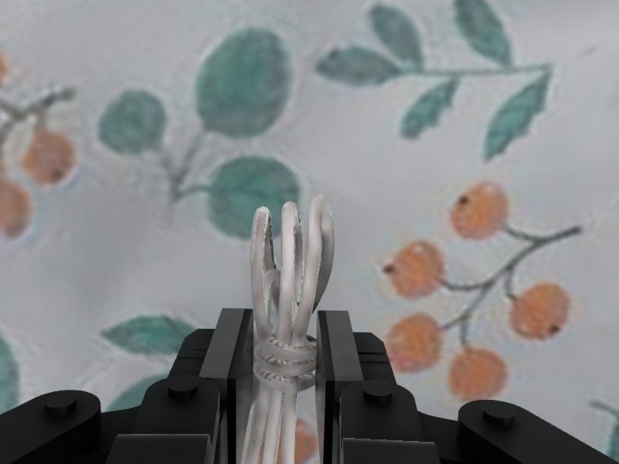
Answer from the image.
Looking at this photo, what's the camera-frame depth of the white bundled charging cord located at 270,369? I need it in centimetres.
15.4 centimetres.

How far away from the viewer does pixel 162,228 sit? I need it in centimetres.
Close to 23.2 centimetres.

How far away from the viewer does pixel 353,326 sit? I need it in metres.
Roughly 0.242 metres from the viewpoint.

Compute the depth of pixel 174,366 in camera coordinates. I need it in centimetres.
Roughly 13.3 centimetres from the viewpoint.

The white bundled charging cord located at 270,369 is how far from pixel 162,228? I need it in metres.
Just about 0.094 metres.

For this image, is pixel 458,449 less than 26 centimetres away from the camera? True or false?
true

